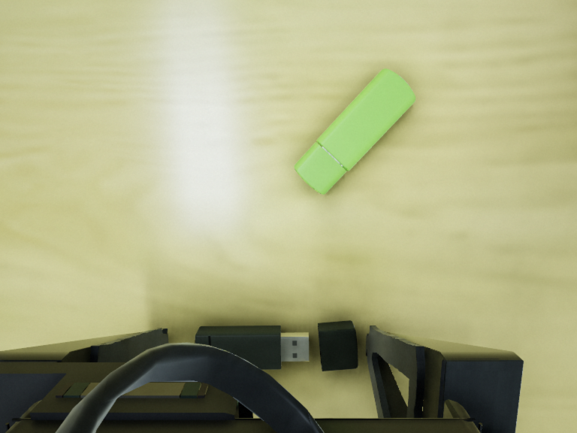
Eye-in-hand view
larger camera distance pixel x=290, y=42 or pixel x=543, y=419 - Pixel x=543, y=419
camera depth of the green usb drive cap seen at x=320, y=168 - 166 mm
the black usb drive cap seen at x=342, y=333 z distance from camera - 176 mm
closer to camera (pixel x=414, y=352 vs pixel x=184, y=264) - Pixel x=414, y=352
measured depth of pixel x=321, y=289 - 184 mm
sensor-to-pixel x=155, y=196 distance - 177 mm
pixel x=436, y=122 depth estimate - 171 mm
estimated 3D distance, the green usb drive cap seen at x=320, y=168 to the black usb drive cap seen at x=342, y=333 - 72 mm
